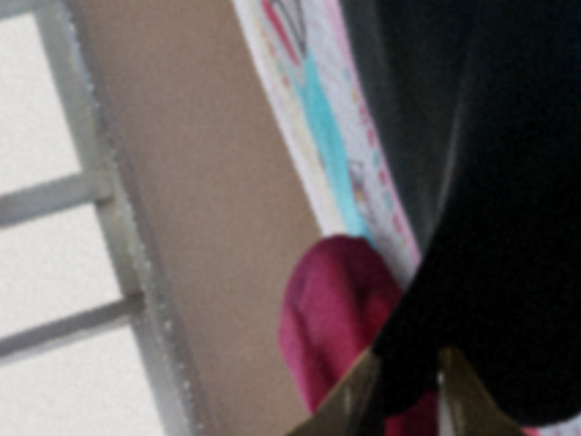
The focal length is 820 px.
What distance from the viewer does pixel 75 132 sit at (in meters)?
1.704

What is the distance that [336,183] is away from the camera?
80.0 centimetres

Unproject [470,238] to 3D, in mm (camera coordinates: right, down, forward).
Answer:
(29, 3, 129)

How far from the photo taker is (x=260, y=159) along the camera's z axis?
149.8cm

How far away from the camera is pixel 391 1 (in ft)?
0.587

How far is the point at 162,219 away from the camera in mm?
1471

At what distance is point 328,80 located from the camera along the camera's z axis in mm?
739

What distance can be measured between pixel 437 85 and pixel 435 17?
0.014 m

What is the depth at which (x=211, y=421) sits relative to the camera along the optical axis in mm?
1355

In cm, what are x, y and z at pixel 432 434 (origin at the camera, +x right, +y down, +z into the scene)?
(10.4, 15.6, 58.0)

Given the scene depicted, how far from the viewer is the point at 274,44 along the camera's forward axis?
2.920ft

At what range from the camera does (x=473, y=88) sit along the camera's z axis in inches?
5.46

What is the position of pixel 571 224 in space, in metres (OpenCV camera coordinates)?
(0.043, 0.001, 0.120)
